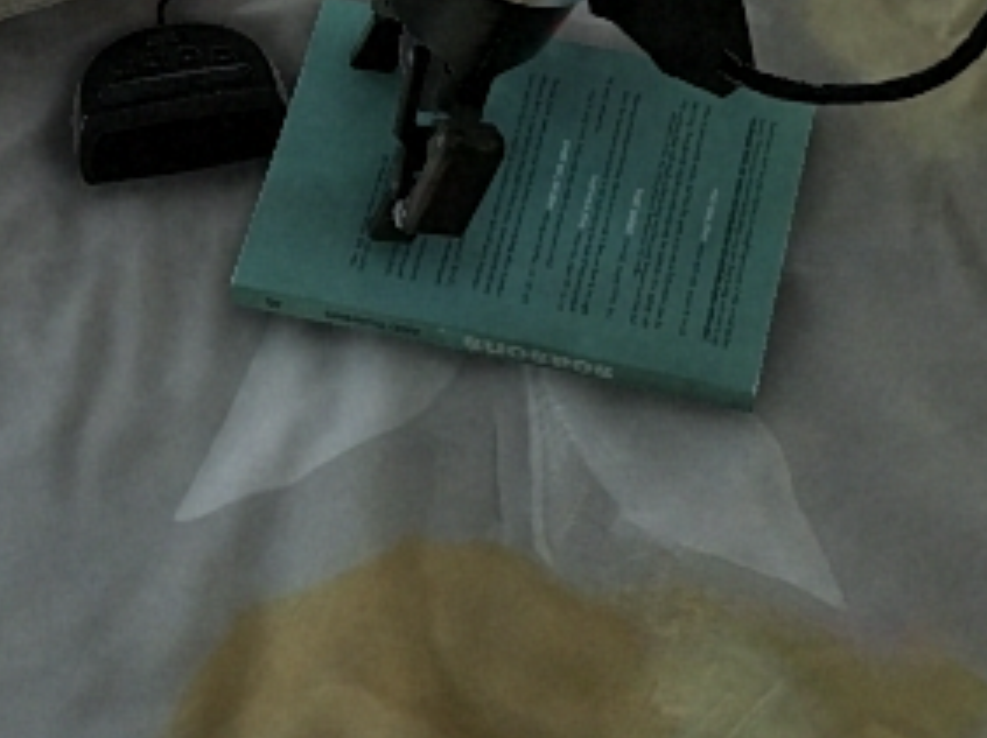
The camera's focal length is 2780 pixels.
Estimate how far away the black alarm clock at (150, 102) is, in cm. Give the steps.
Real span: about 9.6 cm
Edges: (73, 115), (282, 80)
Span in pixels = sqrt((282 - 73)^2 + (115 - 80)^2) = 212 px
Distance = focal length * real span / span in pixels = 2780 * 9.6 / 212 = 125.9 cm
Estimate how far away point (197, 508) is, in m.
1.20
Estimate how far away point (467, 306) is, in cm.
122.2
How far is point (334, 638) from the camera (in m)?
1.15
